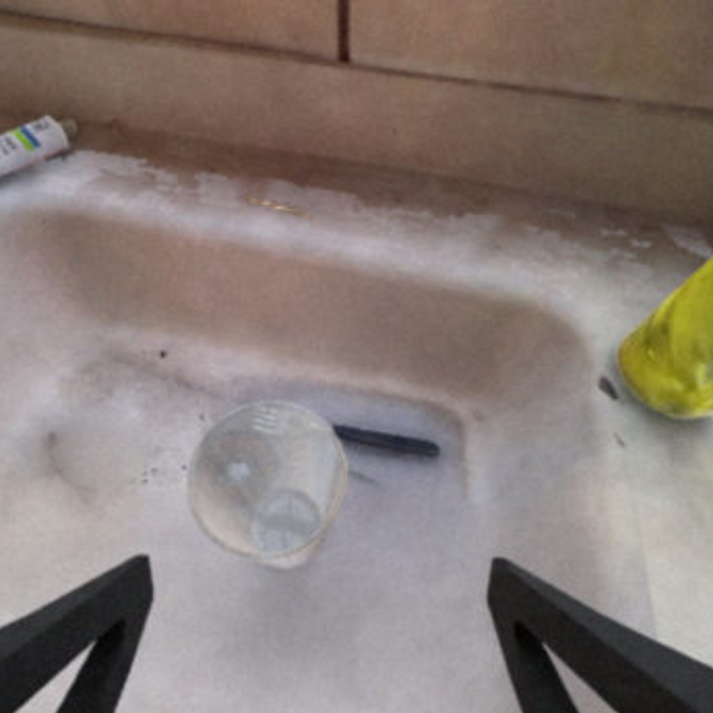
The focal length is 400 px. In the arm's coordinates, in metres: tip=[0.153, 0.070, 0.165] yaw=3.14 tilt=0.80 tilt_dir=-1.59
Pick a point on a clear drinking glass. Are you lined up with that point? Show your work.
Clear drinking glass: pixel (261, 455)
Where the gripper would land if it went straight down: (316, 595)
Gap right in the picture ≈ -0.033 m
Gap up in the picture ≈ 0.070 m
Picture right, in the arm's axes = (cos(yaw), sin(yaw)) = (cos(3.14), sin(3.14)) = (-1.000, 0.002)
Picture up, in the arm's axes = (-sin(yaw), cos(yaw)) = (-0.002, -1.000)
Move = gap right · picture right + gap up · picture up = -0.033 · (-1.000, 0.002) + 0.070 · (-0.002, -1.000) = (0.033, -0.070) m
Target = tip + move = (0.153, 0.070) + (0.033, -0.070) = (0.186, 0.000) m
Length of the move = √(0.033² + (-0.070)²) = 0.077 m
Lined up (within 0.02 m)? 0.077 ≥ 0.02, so no
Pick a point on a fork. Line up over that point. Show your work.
Fork: pixel (381, 441)
Where the gripper would land if it went straight down: (316, 595)
Gap right in the picture ≈ 0.049 m
Gap up in the picture ≈ 0.108 m
Picture right, in the arm's axes = (cos(yaw), sin(yaw)) = (cos(3.14), sin(3.14)) = (-1.000, 0.002)
Picture up, in the arm's axes = (-sin(yaw), cos(yaw)) = (-0.002, -1.000)
Move = gap right · picture right + gap up · picture up = 0.049 · (-1.000, 0.002) + 0.108 · (-0.002, -1.000) = (-0.049, -0.108) m
Target = tip + move = (0.153, 0.070) + (-0.049, -0.108) = (0.104, -0.038) m
Length of the move = √((-0.049)² + (-0.108)²) = 0.119 m
Lined up already (within 0.02 m)? 0.119 ≥ 0.02, so no
